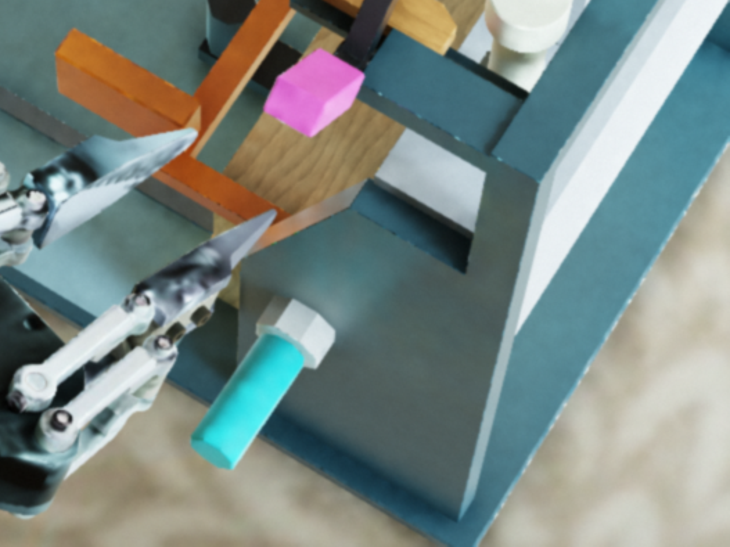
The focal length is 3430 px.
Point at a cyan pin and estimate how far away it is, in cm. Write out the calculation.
Location: (250, 395)
Edges: (206, 460), (288, 341)
Apparent span = √((288 − 206)² + (460 − 341)²) = 145 px
Physical span ≈ 4.8 cm
Distance from the camera = focal length × physical span / apparent span = 3430 × 4.8 / 145 = 113.5 cm
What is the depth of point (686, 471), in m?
1.28
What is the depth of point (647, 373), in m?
1.29
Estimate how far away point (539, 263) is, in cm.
109.4
